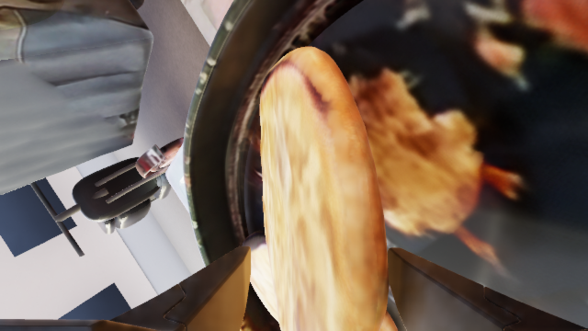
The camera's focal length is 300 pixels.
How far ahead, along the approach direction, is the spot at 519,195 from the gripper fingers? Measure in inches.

1.8 in

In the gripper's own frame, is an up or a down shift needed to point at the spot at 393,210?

down

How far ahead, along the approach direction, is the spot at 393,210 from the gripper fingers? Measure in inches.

3.7 in

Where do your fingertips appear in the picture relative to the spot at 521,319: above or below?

above

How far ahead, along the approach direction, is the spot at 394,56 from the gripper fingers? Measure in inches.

2.7 in

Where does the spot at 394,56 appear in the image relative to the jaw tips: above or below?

above

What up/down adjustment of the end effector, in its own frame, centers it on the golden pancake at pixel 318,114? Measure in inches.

up by 2.0 in

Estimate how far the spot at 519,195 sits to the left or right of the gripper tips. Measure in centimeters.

right by 10.4 cm

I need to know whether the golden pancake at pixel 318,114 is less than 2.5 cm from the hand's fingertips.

no

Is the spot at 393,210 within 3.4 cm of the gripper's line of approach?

no

